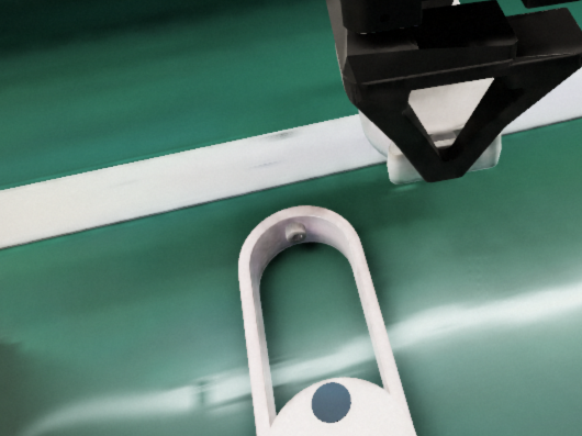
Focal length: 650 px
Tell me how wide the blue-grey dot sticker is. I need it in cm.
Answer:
1.4 cm
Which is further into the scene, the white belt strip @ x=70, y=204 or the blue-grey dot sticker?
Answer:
the white belt strip
